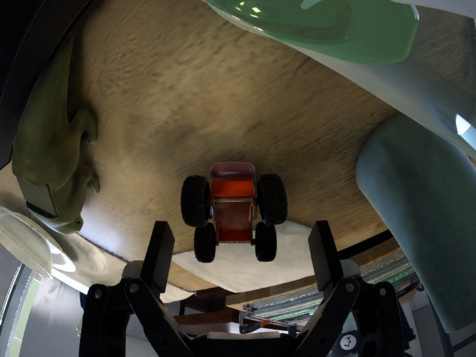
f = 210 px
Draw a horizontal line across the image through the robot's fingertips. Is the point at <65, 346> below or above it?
below
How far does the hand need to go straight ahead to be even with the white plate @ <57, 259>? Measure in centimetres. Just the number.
1.5
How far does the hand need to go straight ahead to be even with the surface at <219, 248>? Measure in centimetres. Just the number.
2.4
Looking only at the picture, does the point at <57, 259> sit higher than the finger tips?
nope
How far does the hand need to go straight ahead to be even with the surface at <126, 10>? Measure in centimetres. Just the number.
2.7
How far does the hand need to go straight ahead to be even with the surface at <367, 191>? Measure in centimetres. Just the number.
0.8
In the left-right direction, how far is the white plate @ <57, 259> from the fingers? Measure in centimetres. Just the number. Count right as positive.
-31.4
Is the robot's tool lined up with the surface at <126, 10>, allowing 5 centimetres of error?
nope
